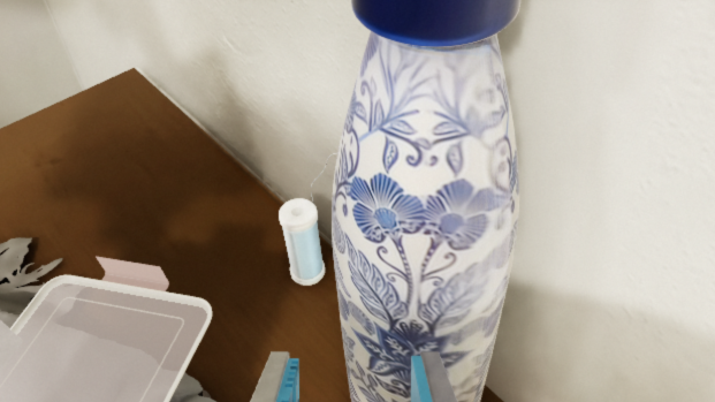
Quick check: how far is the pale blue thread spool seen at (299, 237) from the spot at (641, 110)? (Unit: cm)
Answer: Looks like 22.1 centimeters.
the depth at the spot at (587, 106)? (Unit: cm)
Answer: Around 20.8 centimeters.
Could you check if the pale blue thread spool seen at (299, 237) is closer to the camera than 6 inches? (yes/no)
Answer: No
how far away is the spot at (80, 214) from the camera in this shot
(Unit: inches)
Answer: Close to 18.0 inches.
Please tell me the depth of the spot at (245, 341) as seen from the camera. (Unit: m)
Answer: 0.378 meters, roughly.
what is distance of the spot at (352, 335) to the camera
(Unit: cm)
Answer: The depth is 26.8 centimeters.
